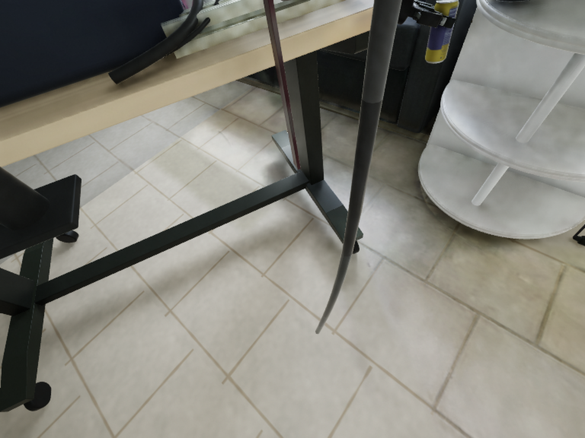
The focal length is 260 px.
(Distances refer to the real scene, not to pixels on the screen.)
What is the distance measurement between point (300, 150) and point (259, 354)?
26.60 inches

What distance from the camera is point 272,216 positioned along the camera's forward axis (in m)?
1.08

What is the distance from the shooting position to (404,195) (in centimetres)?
105.2

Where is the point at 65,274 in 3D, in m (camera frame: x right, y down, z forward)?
(-0.782, 0.193, 0.905)

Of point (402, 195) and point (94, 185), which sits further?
point (94, 185)

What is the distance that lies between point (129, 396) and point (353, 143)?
1.28 meters

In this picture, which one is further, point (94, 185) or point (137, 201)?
point (94, 185)

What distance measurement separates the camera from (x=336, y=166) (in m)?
1.19

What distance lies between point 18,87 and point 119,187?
110.1 cm

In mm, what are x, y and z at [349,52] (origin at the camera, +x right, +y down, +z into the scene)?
(93, -274, 431)

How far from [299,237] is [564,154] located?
2.519 ft

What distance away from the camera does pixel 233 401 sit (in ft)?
2.41

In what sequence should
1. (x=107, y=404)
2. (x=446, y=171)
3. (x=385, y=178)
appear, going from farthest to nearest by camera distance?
(x=385, y=178)
(x=446, y=171)
(x=107, y=404)

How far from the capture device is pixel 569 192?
0.89m

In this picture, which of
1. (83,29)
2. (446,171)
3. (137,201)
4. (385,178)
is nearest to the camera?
(83,29)

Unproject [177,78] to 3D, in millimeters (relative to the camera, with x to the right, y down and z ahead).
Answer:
(-143, -175, 326)

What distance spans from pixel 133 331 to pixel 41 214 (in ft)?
2.80

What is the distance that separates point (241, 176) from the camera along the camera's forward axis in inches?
48.54

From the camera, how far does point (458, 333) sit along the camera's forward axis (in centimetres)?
75.6

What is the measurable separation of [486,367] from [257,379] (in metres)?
0.62

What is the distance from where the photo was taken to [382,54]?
0.167 feet

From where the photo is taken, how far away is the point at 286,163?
1.24m

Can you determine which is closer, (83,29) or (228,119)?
(83,29)
